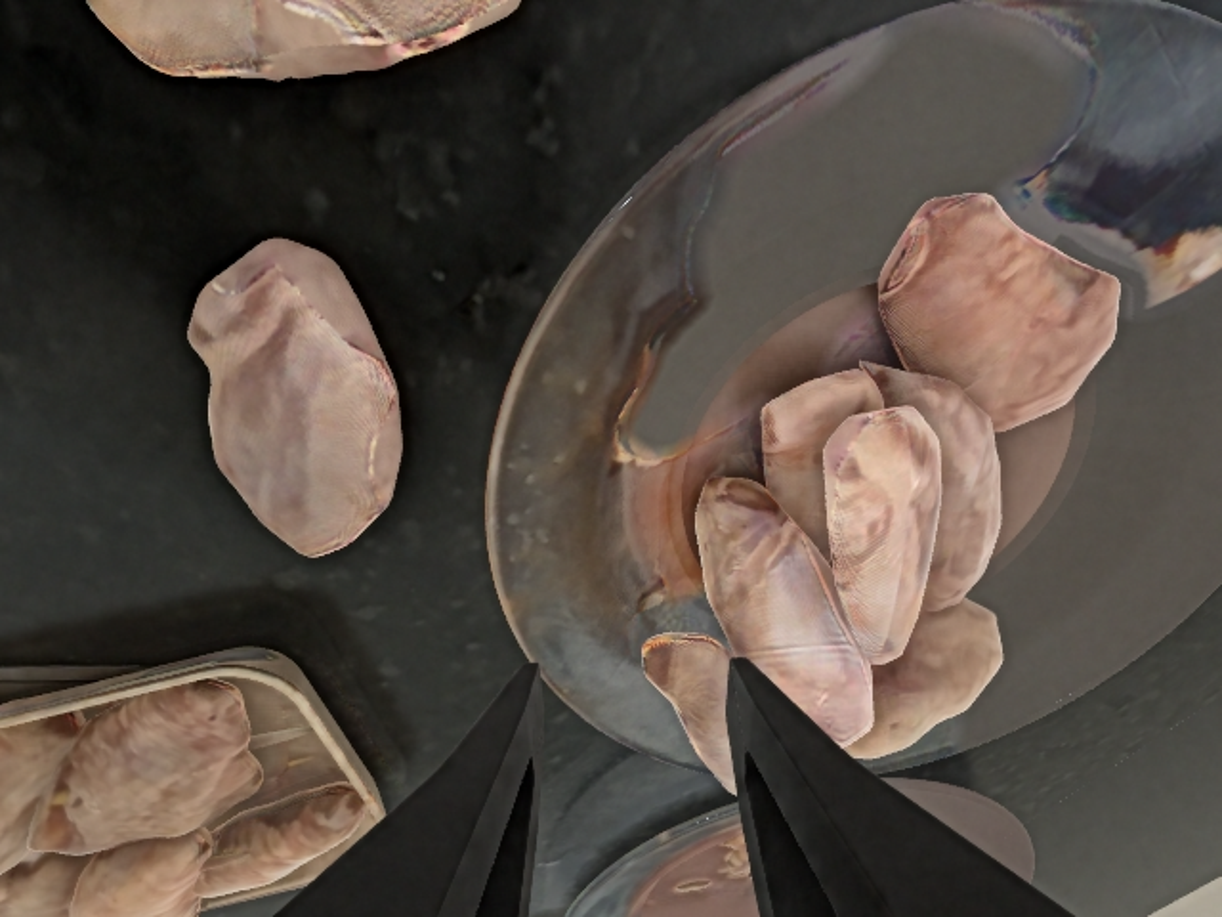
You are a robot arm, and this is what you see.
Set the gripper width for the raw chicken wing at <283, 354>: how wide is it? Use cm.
About 4.6 cm.
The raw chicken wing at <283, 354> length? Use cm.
Around 7.3 cm, longest side.
